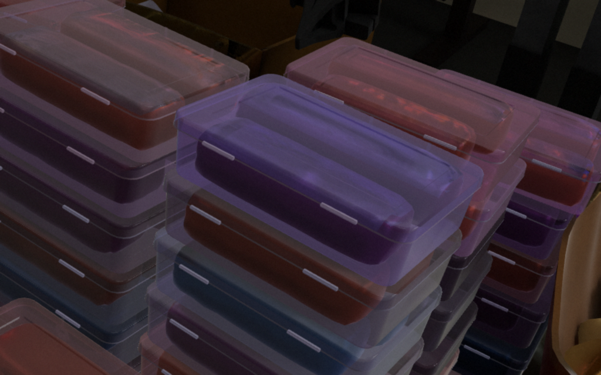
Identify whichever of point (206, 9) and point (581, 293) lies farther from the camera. point (206, 9)
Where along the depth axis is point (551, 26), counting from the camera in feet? 4.0 feet
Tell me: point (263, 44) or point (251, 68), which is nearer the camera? point (251, 68)
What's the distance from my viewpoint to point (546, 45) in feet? 4.1 feet
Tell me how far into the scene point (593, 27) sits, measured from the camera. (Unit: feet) 3.9 feet
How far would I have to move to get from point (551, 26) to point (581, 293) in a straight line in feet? 1.8 feet
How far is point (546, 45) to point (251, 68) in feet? 1.4 feet
